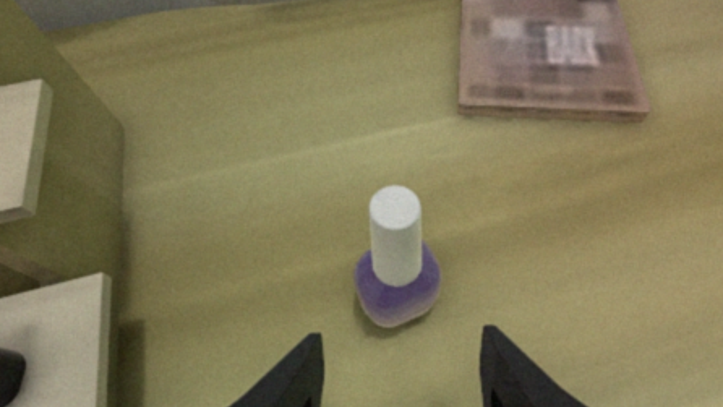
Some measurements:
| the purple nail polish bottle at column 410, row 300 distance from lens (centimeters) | 15.4 |
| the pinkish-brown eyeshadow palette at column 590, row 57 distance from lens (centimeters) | 23.2 |
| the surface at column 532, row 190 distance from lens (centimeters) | 20.5 |
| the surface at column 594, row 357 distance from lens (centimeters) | 16.5 |
